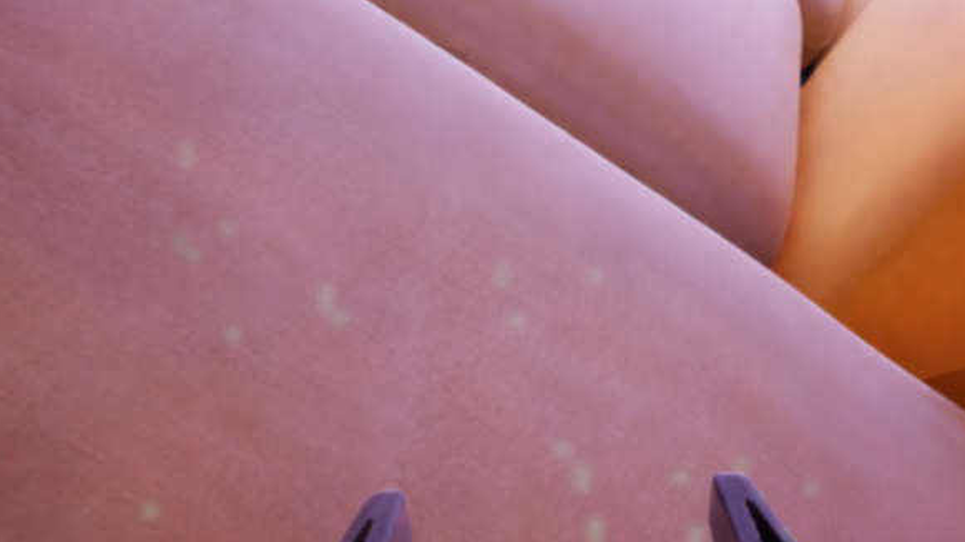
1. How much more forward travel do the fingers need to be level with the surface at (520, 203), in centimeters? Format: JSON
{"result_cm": 30.3}
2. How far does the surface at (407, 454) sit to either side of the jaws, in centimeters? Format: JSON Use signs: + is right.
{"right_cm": -5.5}
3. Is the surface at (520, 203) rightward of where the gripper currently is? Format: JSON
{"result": false}
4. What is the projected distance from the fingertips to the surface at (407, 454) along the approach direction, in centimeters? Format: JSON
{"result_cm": 13.4}
